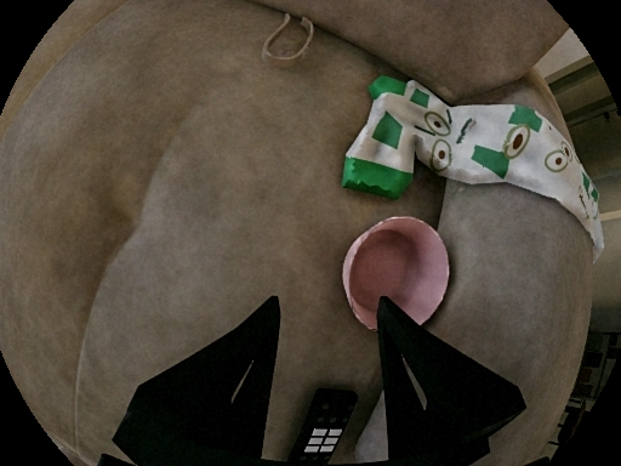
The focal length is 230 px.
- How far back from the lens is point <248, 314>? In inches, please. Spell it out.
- Six inches.
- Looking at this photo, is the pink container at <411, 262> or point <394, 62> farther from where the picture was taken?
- Point <394, 62>.
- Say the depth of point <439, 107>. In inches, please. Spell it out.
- Nine inches.
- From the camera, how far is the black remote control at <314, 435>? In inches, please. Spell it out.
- Five inches.
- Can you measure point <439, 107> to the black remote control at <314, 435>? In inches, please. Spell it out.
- Fourteen inches.
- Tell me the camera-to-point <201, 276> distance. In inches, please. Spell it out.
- Six inches.
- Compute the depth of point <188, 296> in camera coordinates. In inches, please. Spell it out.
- Six inches.
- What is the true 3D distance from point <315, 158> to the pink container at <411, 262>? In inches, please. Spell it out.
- Five inches.
